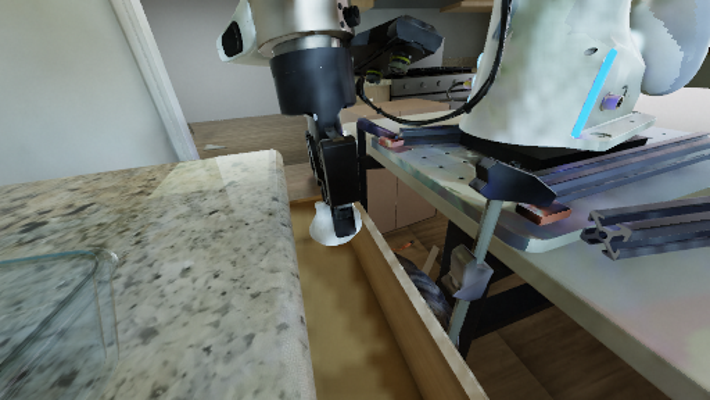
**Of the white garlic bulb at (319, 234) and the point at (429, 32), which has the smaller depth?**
The point at (429, 32)

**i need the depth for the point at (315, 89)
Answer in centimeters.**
Approx. 20.2 centimeters

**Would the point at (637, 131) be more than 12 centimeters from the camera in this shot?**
Yep

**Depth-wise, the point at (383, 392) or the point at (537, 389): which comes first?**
The point at (383, 392)

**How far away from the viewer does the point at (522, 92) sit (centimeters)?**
Approx. 24.8 centimeters

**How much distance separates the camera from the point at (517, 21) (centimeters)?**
Approx. 23.4 centimeters

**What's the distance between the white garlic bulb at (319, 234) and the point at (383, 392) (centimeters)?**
Approx. 18.4 centimeters

